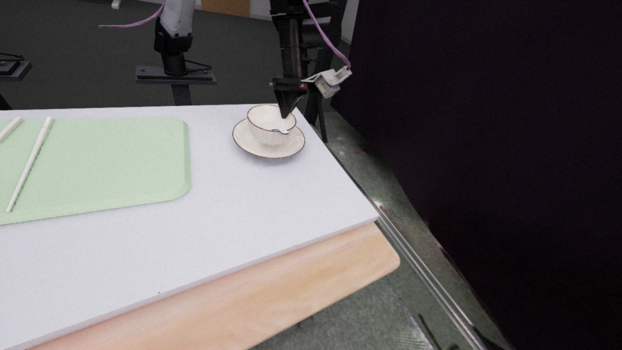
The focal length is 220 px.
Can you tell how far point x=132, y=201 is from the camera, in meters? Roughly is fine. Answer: 0.37
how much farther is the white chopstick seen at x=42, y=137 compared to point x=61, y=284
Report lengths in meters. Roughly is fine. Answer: 0.13
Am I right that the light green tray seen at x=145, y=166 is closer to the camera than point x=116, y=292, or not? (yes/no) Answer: no
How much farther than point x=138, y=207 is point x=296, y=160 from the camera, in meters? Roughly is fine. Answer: 0.18
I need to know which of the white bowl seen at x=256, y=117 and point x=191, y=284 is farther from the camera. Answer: white bowl seen at x=256, y=117
